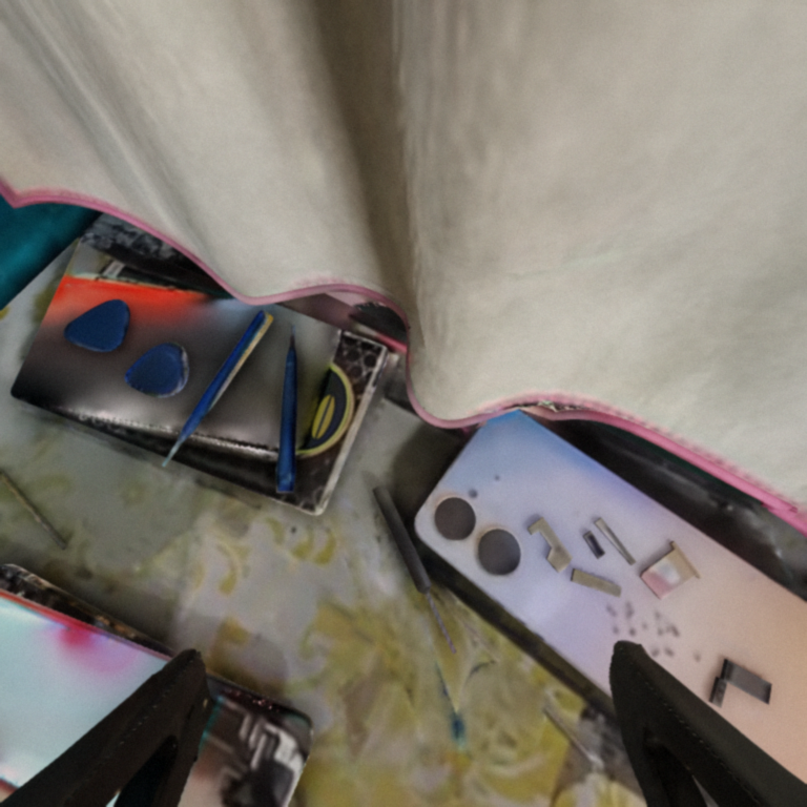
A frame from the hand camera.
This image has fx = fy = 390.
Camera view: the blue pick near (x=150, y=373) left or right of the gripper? left
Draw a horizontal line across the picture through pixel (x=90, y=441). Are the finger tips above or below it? below
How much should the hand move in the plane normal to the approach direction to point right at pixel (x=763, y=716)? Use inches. right by 5.0; down by 2.6
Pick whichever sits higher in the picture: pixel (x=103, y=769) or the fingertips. the fingertips
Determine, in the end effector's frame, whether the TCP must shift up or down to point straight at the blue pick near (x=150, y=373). up
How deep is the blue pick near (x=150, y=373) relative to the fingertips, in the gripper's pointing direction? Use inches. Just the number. 5.1
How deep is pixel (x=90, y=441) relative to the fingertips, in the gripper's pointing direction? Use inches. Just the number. 4.5
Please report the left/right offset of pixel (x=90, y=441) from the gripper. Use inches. left by 6.2
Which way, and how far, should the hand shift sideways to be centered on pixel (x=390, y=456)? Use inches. left by 0.3
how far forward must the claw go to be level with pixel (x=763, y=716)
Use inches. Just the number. 1.2
